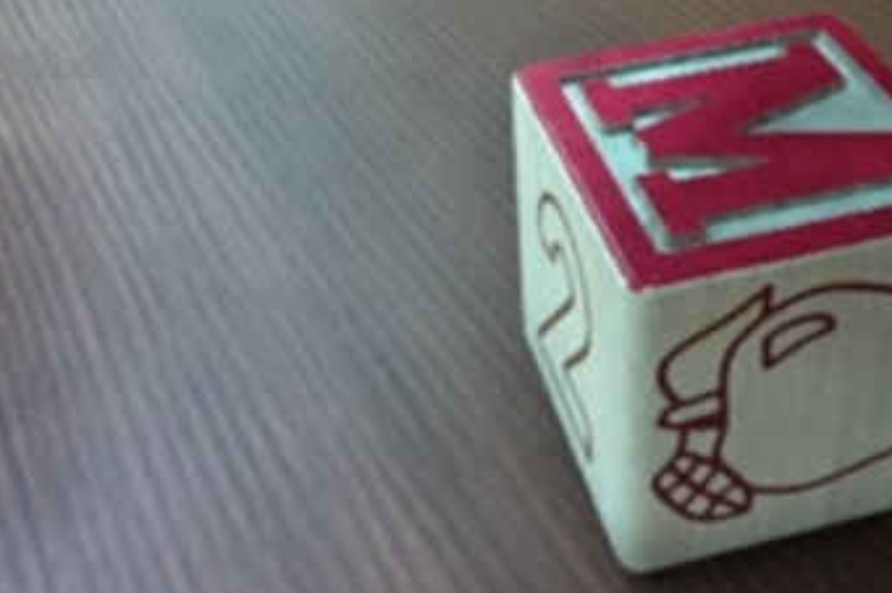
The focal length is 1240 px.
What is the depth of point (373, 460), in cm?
10.8
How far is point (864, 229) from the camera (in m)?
0.083
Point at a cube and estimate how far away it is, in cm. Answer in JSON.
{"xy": [735, 224], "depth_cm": 8.6}
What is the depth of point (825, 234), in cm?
8.3
